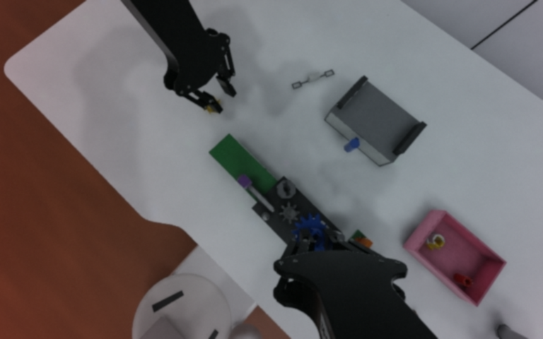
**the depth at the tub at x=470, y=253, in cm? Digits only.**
27.5

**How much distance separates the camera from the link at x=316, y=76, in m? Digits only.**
0.313

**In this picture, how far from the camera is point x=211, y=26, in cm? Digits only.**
34.2

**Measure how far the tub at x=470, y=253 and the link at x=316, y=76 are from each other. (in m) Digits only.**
0.350

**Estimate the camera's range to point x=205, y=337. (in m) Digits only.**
0.623

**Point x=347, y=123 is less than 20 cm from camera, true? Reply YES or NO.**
NO.

